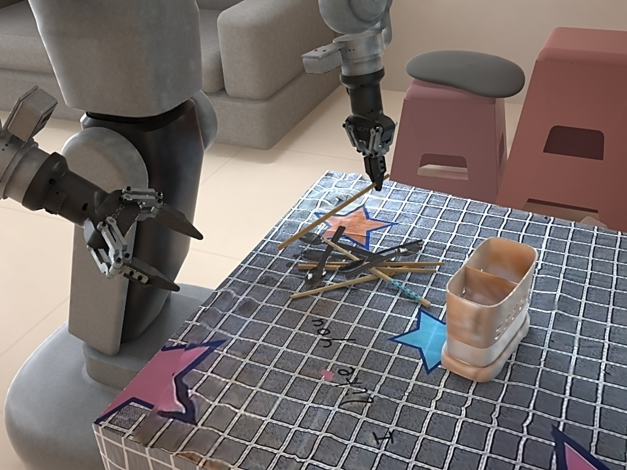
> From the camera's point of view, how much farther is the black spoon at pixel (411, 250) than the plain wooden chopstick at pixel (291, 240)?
Close to 202mm.
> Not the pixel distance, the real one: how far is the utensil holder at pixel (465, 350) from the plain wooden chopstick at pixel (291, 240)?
Around 297mm.
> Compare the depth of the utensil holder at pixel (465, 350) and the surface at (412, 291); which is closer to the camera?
That would be the utensil holder at pixel (465, 350).
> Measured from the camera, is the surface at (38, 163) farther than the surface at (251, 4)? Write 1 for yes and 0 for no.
0
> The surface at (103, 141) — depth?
Around 1001mm.
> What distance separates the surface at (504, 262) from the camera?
It's about 1010mm away.
